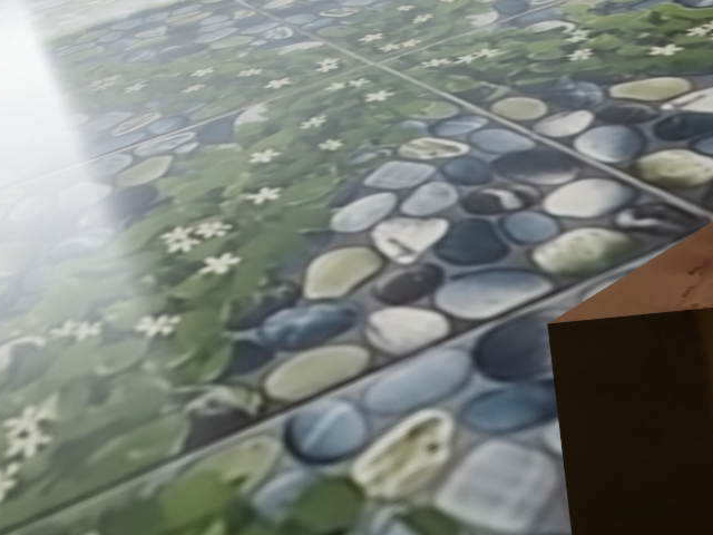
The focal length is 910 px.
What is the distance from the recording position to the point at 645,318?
0.212 metres

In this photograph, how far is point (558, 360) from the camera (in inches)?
8.68

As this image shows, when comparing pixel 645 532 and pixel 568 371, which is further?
pixel 645 532

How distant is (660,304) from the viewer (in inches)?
8.40

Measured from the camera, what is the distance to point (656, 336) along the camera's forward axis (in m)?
0.214

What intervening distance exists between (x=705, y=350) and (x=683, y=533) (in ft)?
0.196

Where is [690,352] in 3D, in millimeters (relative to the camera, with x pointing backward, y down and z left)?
(-215, 20, -78)

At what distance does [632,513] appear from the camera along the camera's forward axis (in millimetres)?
243

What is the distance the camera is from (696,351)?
215mm

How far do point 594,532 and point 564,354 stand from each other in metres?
0.060

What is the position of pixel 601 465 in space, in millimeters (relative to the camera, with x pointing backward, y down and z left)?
(-236, 51, -63)

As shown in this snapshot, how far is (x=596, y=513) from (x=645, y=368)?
49 millimetres

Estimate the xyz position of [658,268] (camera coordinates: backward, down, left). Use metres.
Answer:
(-0.227, 0.000, -0.075)

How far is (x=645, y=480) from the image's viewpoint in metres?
0.236

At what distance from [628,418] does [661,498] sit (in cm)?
2.8

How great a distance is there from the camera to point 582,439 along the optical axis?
0.232 m

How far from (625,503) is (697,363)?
0.156 ft

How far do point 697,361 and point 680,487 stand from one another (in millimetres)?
40

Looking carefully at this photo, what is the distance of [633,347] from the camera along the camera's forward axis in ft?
0.709

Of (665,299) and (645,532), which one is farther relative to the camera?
(645,532)

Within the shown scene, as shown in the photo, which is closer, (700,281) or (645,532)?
(700,281)
